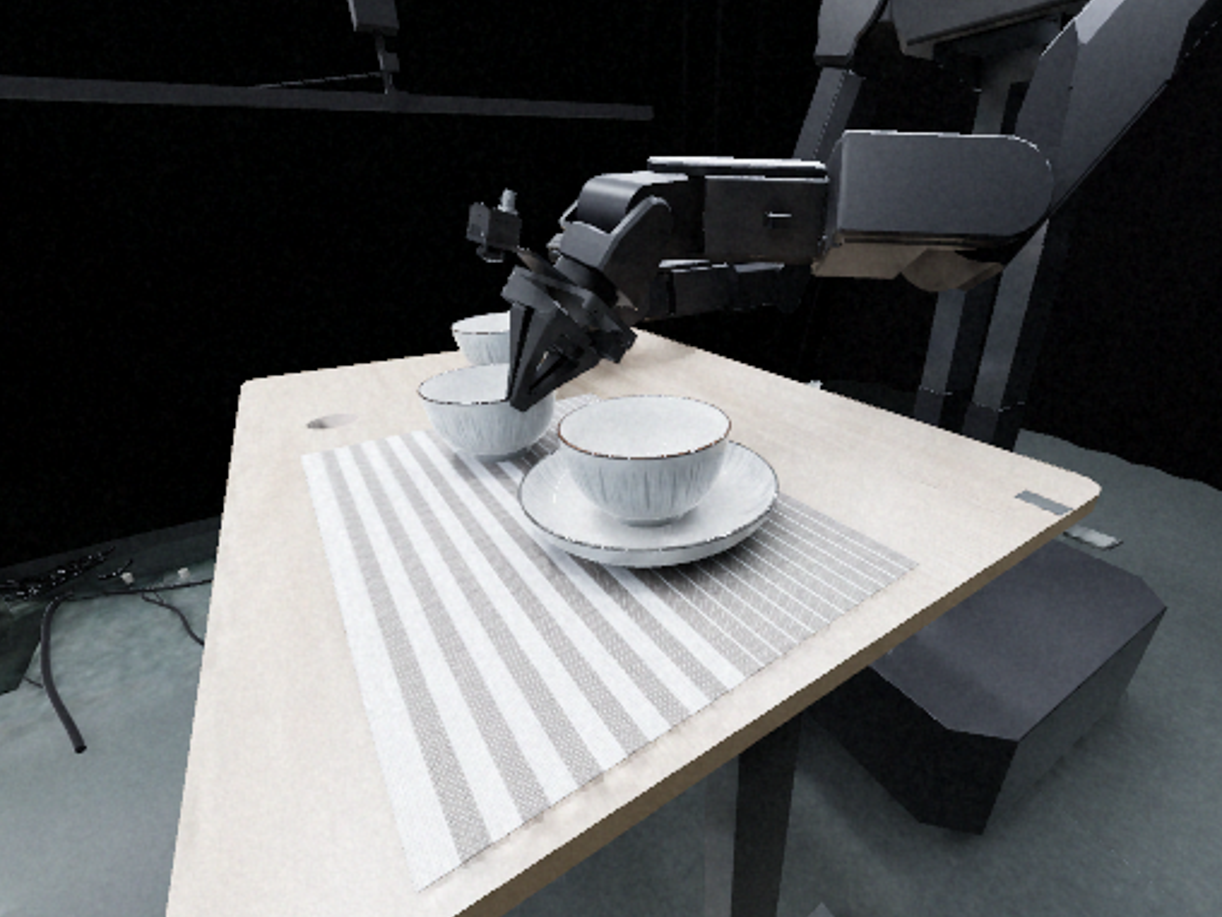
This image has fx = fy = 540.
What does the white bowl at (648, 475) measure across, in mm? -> 100 millimeters.
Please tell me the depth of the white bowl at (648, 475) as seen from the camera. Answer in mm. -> 317 millimeters.
